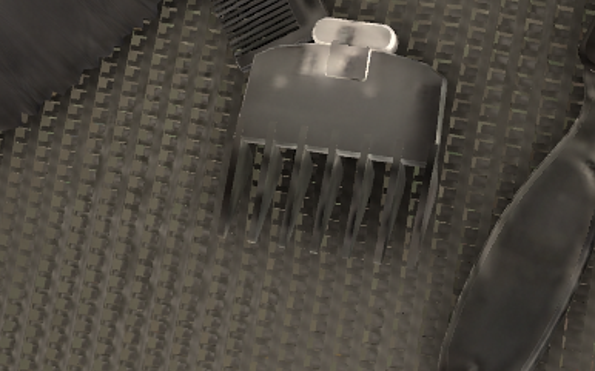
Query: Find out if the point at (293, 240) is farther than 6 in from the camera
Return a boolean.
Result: True
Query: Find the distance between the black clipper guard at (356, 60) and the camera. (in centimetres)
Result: 32.6
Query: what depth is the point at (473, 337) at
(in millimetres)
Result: 316
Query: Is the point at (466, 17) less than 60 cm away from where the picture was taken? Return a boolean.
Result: True
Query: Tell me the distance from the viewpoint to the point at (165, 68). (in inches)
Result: 13.8
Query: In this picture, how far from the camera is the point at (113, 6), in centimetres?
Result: 34.6
